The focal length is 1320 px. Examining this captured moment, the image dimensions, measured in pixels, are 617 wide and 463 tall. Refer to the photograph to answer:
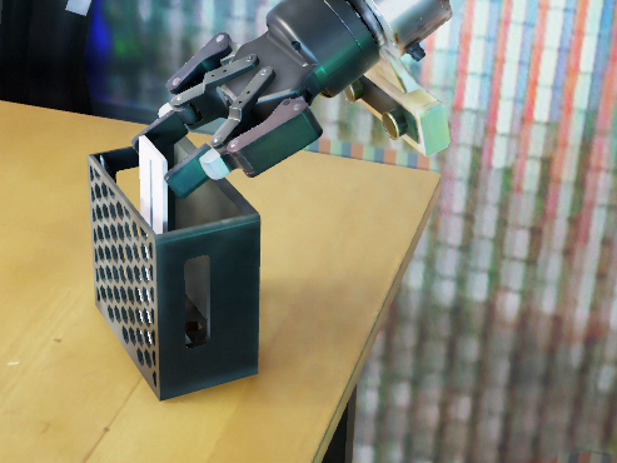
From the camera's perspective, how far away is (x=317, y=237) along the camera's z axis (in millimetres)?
1137

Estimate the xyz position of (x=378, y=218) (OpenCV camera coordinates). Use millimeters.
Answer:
(62, -12, 1168)

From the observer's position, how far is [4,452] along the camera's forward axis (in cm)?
88.3

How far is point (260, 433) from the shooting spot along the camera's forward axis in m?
0.910

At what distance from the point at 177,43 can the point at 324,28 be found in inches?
26.50

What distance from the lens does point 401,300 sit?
1608 millimetres

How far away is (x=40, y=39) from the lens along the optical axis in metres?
1.521

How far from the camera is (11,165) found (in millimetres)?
1228

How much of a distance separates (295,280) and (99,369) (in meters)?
0.191

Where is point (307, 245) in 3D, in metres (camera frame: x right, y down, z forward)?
(-0.001, 0.012, 1.124)

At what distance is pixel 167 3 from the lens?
1.500 metres

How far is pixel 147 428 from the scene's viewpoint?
91.0cm

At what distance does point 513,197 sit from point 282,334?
0.562 m

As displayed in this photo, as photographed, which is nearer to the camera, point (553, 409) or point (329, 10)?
point (329, 10)

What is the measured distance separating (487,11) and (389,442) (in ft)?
1.987

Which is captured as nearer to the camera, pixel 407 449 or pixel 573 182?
pixel 573 182

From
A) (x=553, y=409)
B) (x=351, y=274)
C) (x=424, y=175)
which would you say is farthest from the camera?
(x=553, y=409)
